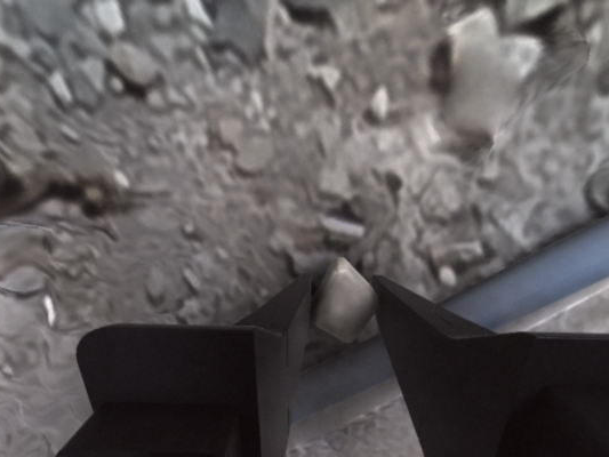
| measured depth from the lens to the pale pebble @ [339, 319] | 3.7 in |
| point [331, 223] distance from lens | 4.3 in |
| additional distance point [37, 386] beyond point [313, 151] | 1.5 in |
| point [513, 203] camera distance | 4.0 in |
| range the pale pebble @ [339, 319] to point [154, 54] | 5.1 in |
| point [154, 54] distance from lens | 3.8 in |
